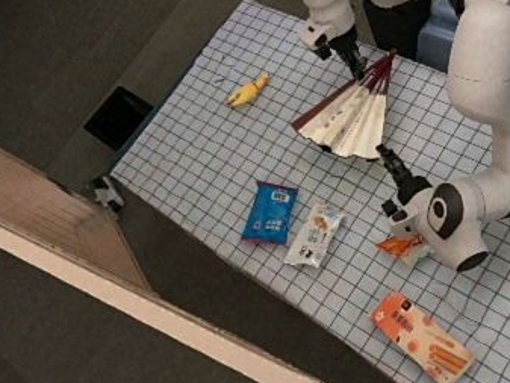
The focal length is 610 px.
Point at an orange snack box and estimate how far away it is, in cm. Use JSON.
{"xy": [433, 345], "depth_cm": 126.2}
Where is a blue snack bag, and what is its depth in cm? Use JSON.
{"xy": [273, 218], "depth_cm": 152.9}
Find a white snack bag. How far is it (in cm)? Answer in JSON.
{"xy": [314, 242], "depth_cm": 146.4}
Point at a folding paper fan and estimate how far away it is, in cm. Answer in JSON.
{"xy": [356, 124], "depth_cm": 144.2}
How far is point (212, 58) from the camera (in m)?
1.87
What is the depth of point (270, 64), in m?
1.79
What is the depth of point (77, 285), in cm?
48.7
